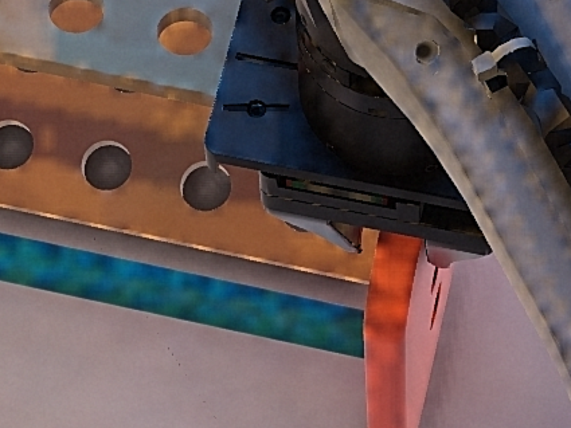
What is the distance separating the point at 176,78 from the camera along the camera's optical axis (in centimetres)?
123.5

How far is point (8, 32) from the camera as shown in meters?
1.243

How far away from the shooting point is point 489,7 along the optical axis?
0.935 m

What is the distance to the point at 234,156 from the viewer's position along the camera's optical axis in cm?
112.9

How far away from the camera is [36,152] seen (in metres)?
1.374

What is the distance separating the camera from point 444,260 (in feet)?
3.913

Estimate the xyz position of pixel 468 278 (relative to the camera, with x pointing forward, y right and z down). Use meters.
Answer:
(1.373, 0.062, 0.022)

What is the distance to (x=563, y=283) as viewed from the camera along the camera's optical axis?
0.918m

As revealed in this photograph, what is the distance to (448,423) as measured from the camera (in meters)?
1.364

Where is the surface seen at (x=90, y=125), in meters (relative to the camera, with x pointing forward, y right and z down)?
(1.375, -0.067, -0.030)

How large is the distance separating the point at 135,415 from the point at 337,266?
87 mm

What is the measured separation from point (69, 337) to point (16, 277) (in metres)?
0.094

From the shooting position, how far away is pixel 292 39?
45.11 inches

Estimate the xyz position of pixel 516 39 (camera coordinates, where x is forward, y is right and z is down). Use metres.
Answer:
(0.928, 0.053, -0.040)
